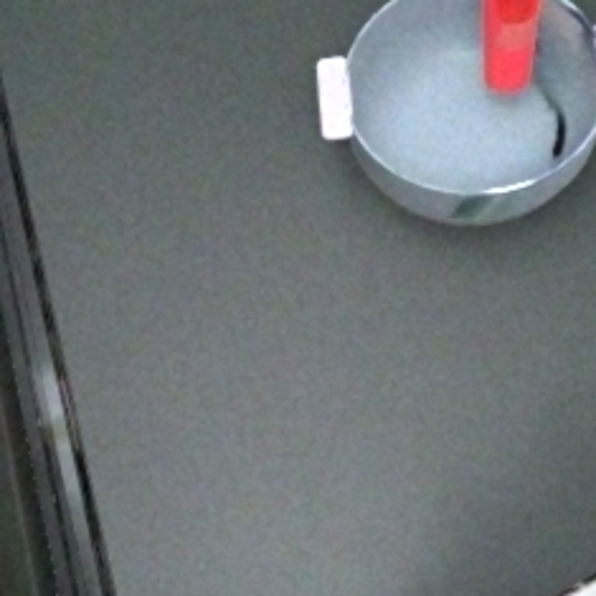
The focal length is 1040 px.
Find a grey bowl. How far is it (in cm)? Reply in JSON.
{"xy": [429, 90], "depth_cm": 53.0}
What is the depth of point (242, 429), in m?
0.48
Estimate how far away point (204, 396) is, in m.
0.49
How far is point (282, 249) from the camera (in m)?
0.52
